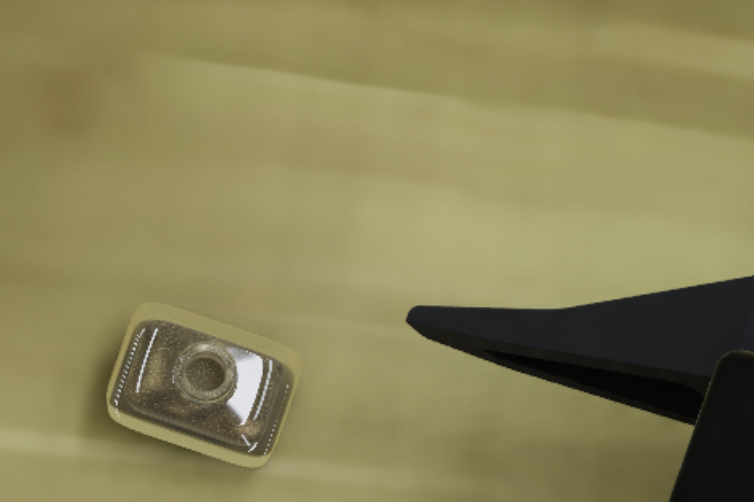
the glittery nail polish bottle at (211, 407) z distance from camera - 28.8 inches
the glittery nail polish bottle at (211, 407) aperture needed - 1.4 inches
